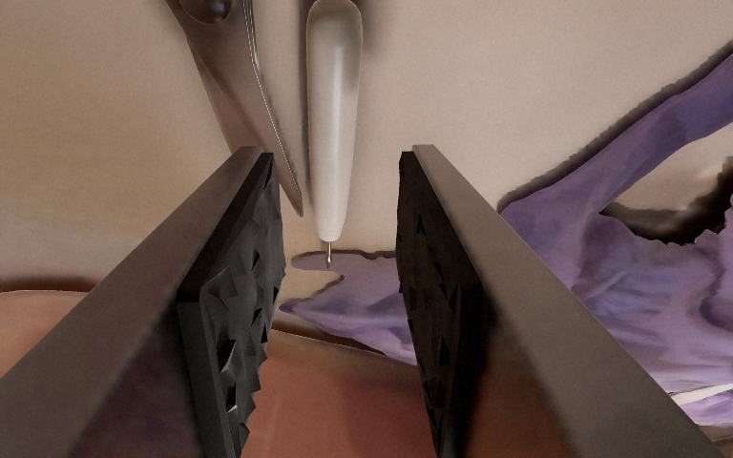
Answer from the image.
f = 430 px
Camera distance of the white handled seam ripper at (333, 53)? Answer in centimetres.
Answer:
approximately 8.0 cm
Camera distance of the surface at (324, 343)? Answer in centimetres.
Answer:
approximately 19.0 cm
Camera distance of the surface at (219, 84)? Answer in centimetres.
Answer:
approximately 8.9 cm
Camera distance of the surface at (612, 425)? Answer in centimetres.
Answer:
approximately 2.4 cm
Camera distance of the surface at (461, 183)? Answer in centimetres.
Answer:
approximately 5.8 cm
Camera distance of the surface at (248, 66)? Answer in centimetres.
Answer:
approximately 8.6 cm
